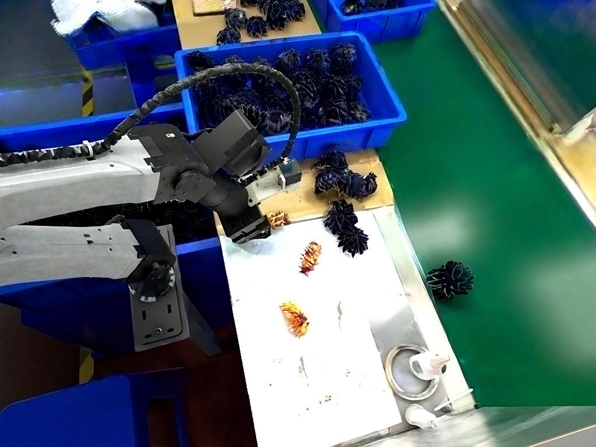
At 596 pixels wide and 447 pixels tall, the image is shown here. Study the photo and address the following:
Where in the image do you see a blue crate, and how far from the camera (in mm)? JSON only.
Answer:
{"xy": [156, 43], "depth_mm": 1278}

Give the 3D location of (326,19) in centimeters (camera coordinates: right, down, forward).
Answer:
(7.5, -52.8, 97.1)

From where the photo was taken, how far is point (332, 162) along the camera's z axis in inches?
28.83

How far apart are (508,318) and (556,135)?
47.2 centimetres

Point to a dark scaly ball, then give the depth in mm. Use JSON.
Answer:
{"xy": [352, 7], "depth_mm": 999}

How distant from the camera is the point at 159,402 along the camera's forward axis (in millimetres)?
1238

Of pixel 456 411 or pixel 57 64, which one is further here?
pixel 57 64

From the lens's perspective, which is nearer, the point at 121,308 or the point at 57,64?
the point at 121,308

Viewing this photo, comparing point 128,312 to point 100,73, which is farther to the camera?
point 100,73

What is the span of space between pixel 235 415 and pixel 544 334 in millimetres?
962

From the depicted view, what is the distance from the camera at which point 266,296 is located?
0.659 m

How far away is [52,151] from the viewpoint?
32.5cm

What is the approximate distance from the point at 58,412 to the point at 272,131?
758 mm

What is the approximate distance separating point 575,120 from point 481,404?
2.114ft

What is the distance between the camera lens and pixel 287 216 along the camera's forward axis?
28.32 inches

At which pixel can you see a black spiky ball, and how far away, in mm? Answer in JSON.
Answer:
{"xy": [306, 94], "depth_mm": 721}

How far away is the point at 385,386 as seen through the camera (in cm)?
60.5

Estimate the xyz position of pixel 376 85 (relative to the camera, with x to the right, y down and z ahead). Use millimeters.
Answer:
(169, -297, 810)

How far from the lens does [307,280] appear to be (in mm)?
677

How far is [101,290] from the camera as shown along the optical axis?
34.91 inches
